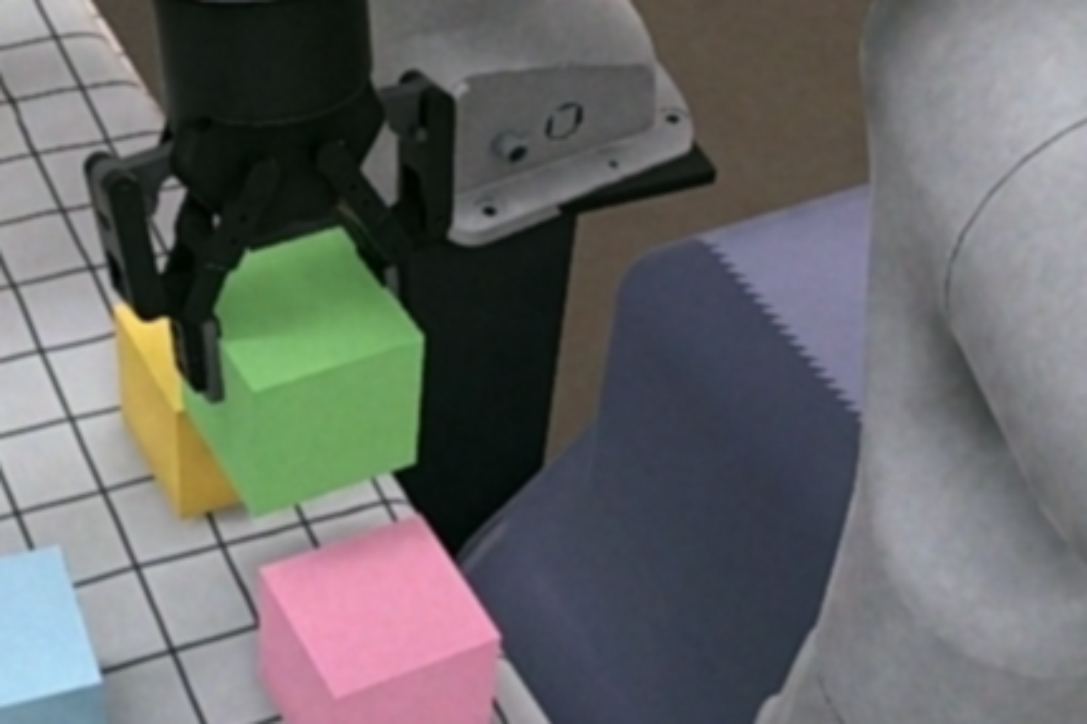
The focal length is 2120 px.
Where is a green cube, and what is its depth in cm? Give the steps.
Location: (286, 369)
Endpoints: (260, 249), (342, 487)
Apparent size = √((342 - 260)² + (487 - 249)²) = 252 px
True size ≈ 9.7 cm
Distance from the camera = focal length × true size / apparent size = 2120 × 9.7 / 252 = 81.6 cm
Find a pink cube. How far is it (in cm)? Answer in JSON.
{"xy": [407, 674], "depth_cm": 80.2}
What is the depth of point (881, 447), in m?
0.658
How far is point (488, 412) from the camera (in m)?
1.214
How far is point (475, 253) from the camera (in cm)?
111.8
